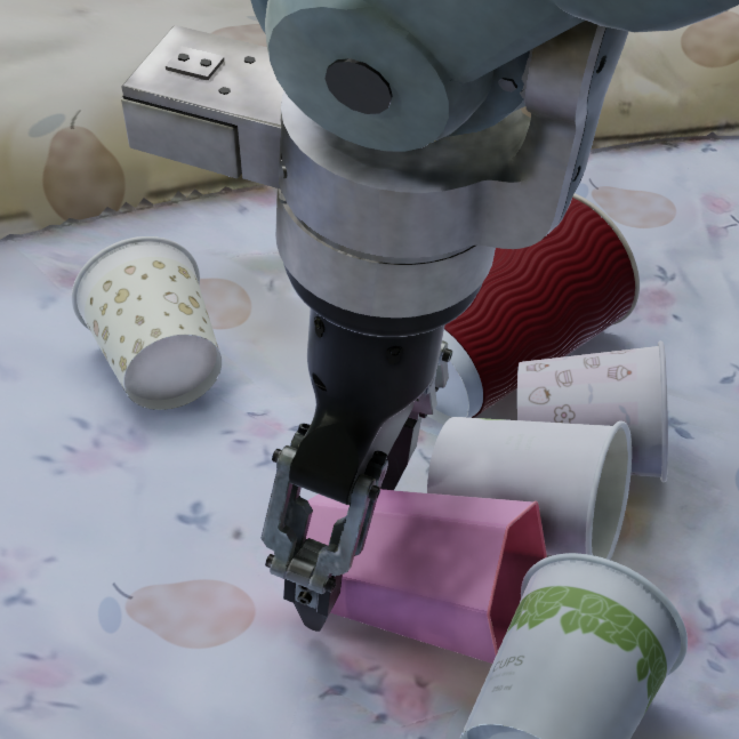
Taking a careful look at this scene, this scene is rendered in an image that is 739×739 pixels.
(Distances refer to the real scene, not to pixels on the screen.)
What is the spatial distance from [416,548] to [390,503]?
31 millimetres

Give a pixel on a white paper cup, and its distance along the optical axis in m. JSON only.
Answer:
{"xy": [546, 731], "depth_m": 0.476}

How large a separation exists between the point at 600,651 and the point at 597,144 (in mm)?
511

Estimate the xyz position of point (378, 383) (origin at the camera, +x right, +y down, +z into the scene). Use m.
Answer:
(0.003, 0.005, 0.478)

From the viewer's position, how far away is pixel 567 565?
20.94 inches

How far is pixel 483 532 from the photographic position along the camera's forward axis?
0.546 metres

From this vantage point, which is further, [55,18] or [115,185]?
[55,18]

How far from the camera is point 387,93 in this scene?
0.356 meters

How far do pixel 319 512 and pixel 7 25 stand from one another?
47.7cm

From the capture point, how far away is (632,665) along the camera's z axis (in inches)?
19.83

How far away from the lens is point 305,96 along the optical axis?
37.4 cm

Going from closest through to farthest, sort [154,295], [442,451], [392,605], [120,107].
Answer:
1. [392,605]
2. [442,451]
3. [154,295]
4. [120,107]

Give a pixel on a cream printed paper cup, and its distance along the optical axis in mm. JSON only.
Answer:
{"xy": [134, 292], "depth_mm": 700}

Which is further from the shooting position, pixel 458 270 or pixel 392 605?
pixel 392 605

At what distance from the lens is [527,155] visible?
39.5cm

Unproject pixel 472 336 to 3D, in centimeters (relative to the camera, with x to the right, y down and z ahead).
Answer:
(5.3, -1.7, 69.1)

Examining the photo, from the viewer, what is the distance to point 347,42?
34.8 cm

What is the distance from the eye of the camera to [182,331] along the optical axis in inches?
26.98

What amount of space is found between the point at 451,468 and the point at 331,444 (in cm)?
13.4
